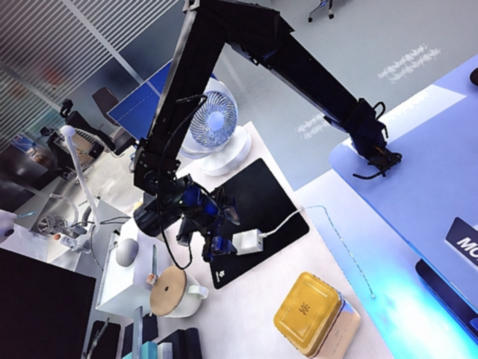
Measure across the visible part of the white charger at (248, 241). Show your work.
Physical size ~ 4.7 cm
Edge pixels: (246, 231), (250, 252)
Size in pixels = sqrt((250 - 246)**2 + (252 - 231)**2) = 21 px
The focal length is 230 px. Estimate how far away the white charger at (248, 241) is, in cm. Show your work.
Depth = focal length * physical size / size in pixels = 230 * 4.7 / 21 = 51.5 cm
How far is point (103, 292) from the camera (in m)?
0.555
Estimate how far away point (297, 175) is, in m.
1.608
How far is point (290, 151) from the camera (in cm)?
179.6
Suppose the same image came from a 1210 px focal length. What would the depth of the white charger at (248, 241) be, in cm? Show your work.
Depth = focal length * physical size / size in pixels = 1210 * 4.7 / 21 = 270.8 cm
